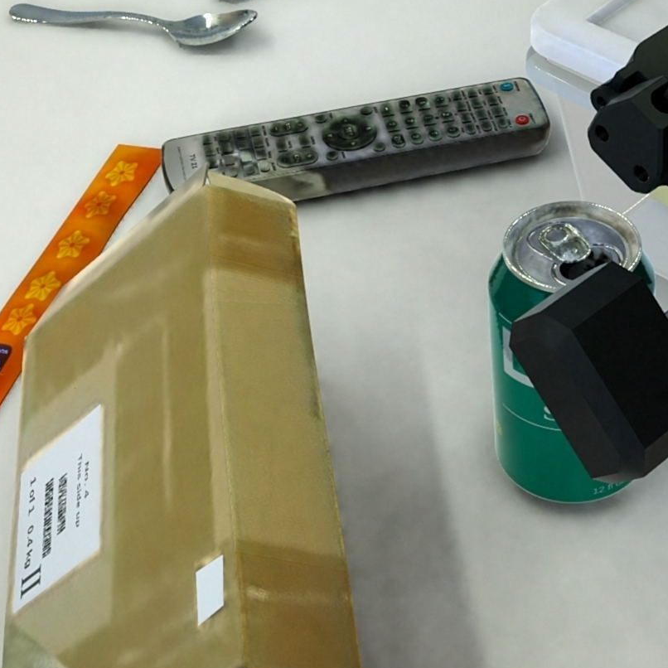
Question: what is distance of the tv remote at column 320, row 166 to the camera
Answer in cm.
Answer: Around 85.3 cm.

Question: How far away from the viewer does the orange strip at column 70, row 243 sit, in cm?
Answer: Close to 85.6 cm.

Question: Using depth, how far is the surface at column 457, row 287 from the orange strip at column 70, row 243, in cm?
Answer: Just about 20.4 cm.

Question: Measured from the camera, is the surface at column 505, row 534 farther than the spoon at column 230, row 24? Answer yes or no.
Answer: No

